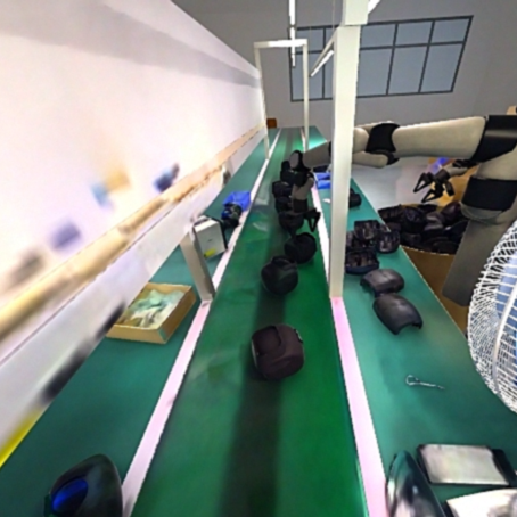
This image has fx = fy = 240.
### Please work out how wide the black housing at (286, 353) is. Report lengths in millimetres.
approximately 112mm

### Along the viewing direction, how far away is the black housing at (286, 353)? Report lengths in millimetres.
approximately 532mm

